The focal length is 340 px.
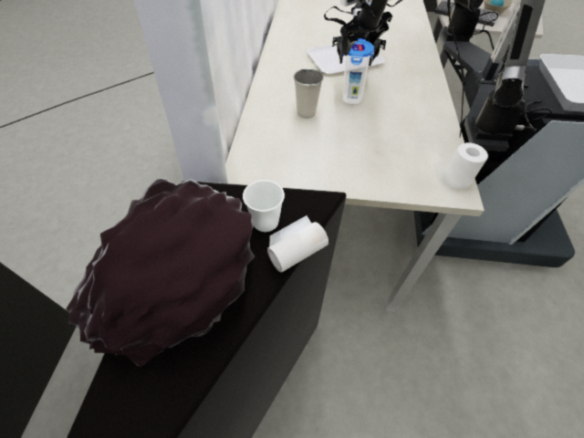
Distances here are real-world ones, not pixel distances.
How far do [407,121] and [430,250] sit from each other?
16.21 inches

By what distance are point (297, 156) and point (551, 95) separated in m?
0.89

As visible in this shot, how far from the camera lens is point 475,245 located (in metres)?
1.51

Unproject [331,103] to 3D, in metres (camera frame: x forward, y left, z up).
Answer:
(1.110, -0.131, 0.381)

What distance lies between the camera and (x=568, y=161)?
1133mm

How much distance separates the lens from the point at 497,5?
1.69 m

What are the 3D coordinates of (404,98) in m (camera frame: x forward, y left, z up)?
(1.135, -0.380, 0.408)

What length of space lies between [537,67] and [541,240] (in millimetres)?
753

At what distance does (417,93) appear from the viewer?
3.782 feet

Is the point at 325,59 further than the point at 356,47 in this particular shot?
Yes

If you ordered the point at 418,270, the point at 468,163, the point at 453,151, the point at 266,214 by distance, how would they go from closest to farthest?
the point at 266,214 < the point at 468,163 < the point at 453,151 < the point at 418,270

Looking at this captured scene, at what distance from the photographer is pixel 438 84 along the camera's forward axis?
118.8 centimetres

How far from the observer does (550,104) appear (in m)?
1.08

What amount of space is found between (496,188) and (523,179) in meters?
0.09

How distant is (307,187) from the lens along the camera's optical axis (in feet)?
2.91

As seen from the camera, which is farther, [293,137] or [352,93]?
[352,93]

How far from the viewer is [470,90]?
1186 mm
